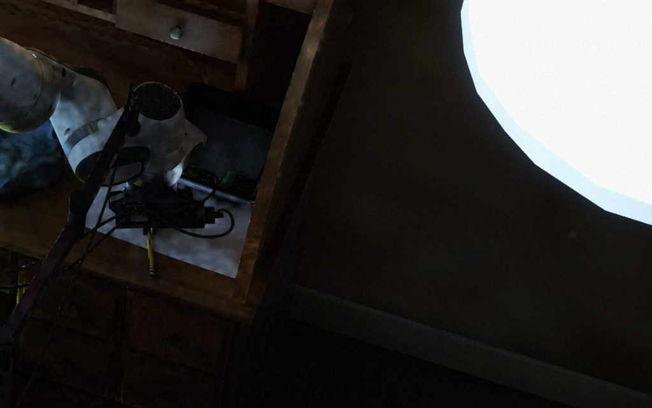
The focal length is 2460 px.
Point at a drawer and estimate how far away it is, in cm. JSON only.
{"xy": [142, 16], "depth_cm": 383.0}
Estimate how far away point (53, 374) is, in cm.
400.8
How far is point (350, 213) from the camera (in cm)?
445.2
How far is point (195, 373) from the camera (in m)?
3.905
